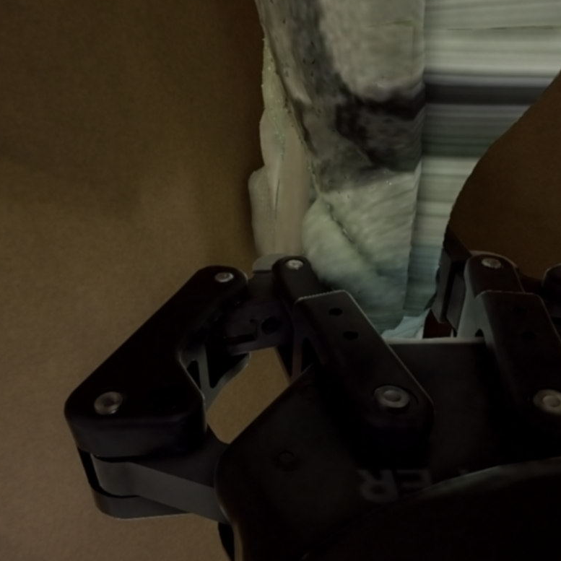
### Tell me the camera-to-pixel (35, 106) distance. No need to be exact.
14 cm

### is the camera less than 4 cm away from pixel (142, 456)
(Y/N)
N

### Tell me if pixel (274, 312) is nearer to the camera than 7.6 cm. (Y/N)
N

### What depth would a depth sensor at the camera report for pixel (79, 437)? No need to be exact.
8 cm

